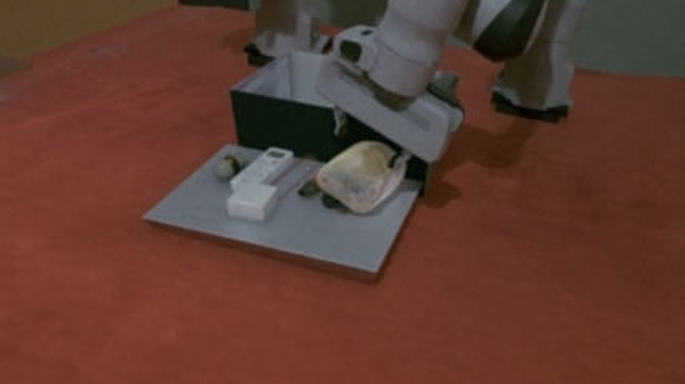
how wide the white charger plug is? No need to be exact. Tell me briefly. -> The white charger plug: about 0.06 m.
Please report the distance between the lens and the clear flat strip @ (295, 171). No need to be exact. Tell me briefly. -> Roughly 0.80 m from the viewpoint.
